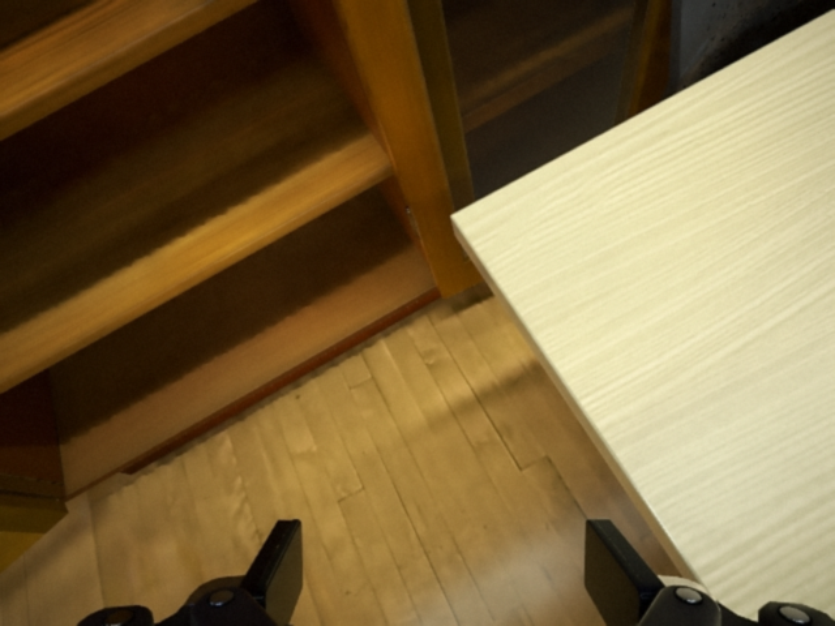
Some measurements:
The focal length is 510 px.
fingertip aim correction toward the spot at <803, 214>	25.1 cm to the right; 12.7 cm up
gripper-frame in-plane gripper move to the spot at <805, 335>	22.6 cm to the right; 4.9 cm up
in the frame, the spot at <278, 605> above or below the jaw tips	below
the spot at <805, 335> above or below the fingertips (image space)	above
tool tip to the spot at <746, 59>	44.9 cm
